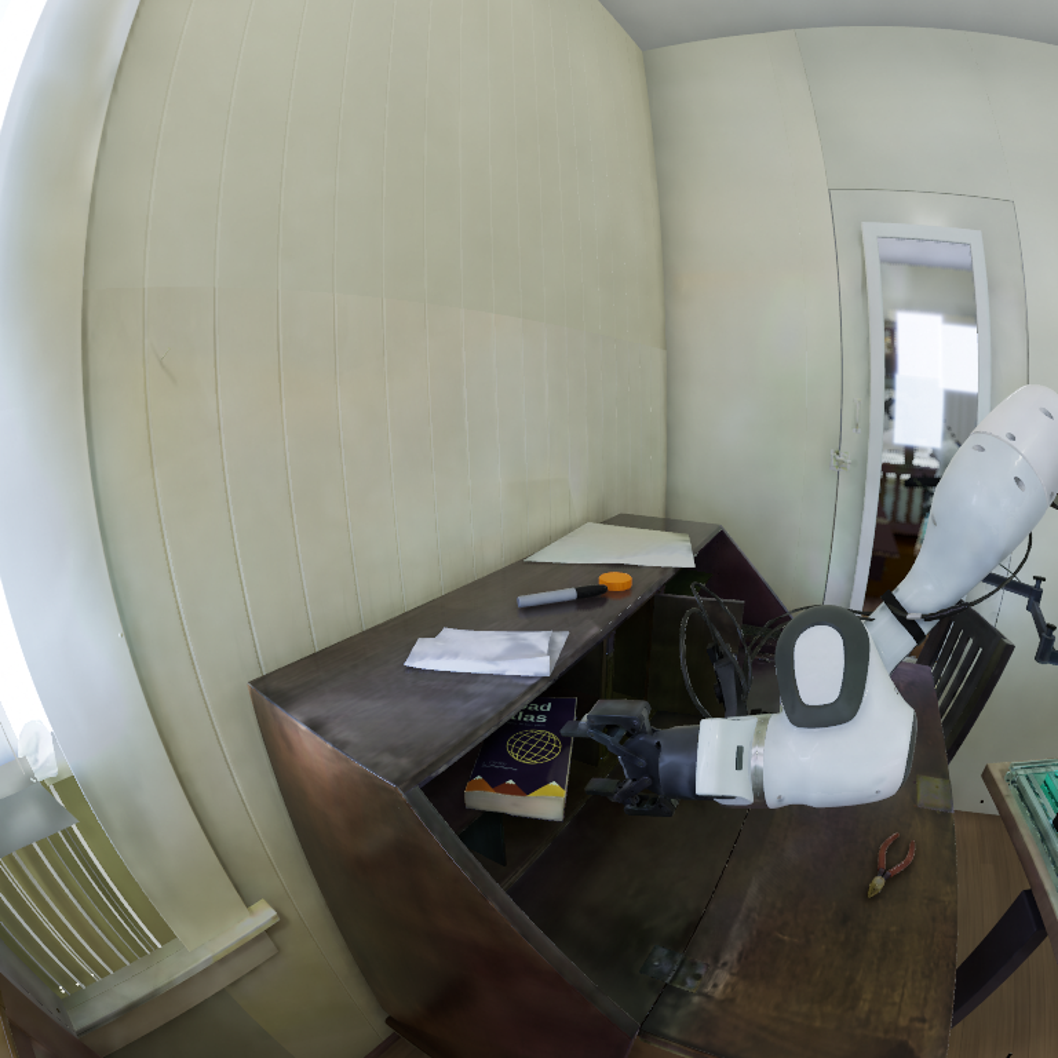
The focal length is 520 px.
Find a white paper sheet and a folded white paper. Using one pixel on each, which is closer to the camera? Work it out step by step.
White paper sheet: at (624, 540), depth ~ 105.5 cm
Folded white paper: at (520, 648), depth ~ 60.4 cm
Depths: 60.4 < 105.5
Answer: folded white paper
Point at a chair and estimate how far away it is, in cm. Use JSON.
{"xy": [989, 638], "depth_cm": 88.8}
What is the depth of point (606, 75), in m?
1.080
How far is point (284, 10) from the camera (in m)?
0.382
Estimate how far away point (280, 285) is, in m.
0.516
